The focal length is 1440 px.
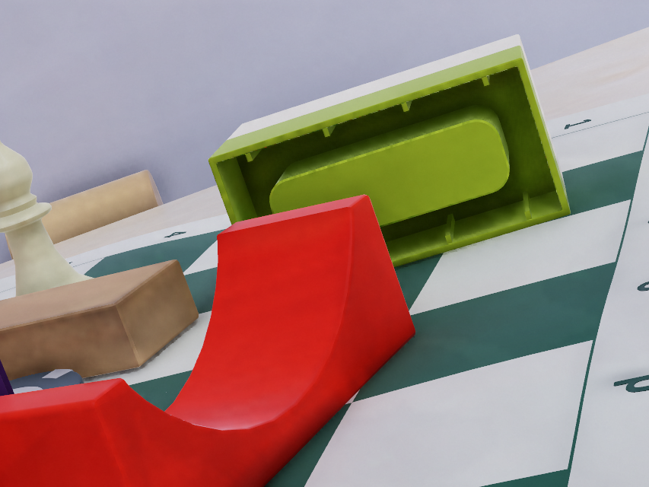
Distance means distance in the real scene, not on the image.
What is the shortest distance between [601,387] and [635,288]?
3.6cm

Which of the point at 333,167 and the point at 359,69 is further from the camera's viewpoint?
the point at 359,69

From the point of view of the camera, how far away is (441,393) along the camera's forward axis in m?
0.20

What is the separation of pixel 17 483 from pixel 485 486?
0.192ft

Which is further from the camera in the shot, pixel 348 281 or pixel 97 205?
pixel 97 205

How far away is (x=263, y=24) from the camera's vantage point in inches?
19.72

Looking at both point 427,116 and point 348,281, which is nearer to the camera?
point 348,281

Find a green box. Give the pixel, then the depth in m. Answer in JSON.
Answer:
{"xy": [468, 119], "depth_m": 0.275}

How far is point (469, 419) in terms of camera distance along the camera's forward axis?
0.19 meters

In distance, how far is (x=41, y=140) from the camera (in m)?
0.50

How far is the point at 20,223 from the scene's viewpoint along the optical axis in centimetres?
31.6

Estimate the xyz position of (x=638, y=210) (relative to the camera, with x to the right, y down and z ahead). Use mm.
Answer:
(57, -6, 262)

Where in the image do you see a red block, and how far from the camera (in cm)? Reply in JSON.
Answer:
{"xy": [278, 351], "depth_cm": 22.1}

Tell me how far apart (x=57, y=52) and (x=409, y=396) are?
1.035 ft

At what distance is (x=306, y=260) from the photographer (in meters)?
0.23

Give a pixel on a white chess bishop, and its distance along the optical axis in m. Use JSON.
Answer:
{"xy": [4, 189], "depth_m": 0.315}

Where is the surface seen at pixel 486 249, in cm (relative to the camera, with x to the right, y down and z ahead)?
(3.1, 0.1, 27.2)

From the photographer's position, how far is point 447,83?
272 millimetres

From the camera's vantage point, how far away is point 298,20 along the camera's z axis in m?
0.50

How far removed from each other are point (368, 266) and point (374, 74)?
29.0cm
